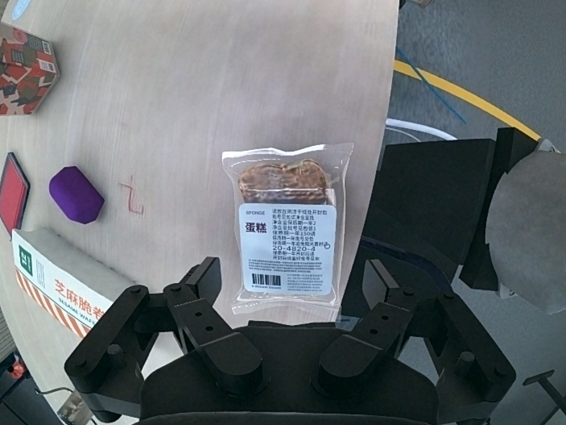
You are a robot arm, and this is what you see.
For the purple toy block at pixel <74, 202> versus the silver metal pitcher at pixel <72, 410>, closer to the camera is the purple toy block.
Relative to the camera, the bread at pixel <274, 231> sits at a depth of 6.9 in.
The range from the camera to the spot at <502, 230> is 6.9 in.
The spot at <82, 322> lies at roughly 8.1 in from the camera.
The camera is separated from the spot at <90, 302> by 7.9 in.
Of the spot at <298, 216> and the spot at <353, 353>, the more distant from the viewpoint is the spot at <298, 216>.
